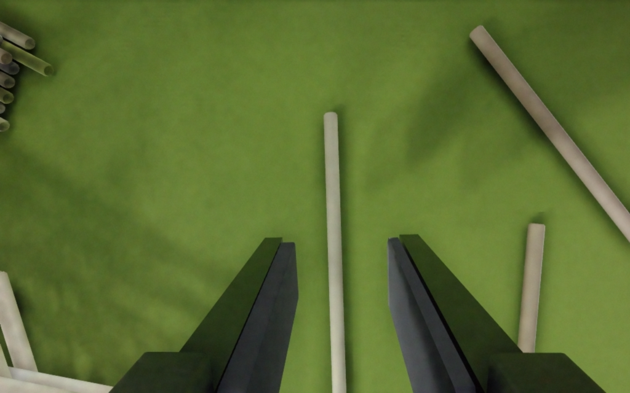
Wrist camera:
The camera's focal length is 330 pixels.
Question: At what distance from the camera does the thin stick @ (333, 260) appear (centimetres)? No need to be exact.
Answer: 10

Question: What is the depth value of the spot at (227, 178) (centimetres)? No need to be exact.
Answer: 11

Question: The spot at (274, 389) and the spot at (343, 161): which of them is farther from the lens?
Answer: spot at (343, 161)

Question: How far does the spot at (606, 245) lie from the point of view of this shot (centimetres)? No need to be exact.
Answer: 10

